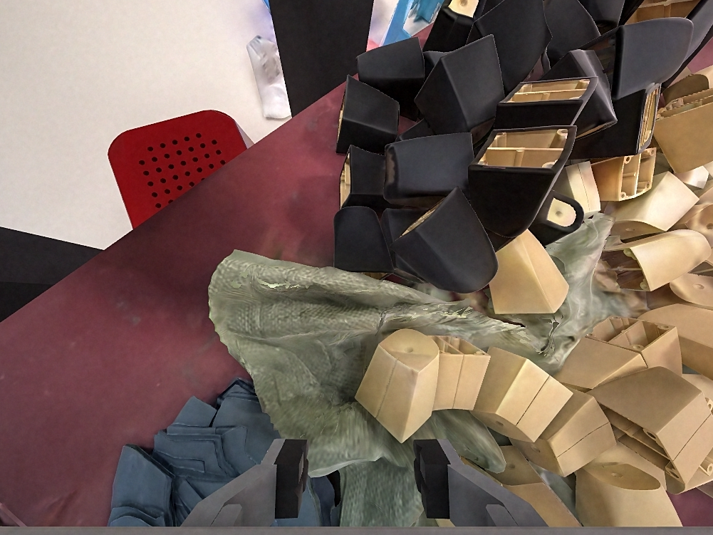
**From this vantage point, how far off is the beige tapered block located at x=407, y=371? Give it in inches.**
7.2 in

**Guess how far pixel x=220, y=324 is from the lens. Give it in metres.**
0.186 m

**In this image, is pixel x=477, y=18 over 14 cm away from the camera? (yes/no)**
yes

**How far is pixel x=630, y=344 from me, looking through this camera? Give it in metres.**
0.258 m

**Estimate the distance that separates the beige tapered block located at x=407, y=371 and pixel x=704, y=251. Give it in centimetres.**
37.3 cm

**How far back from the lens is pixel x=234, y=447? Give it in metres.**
0.198 m

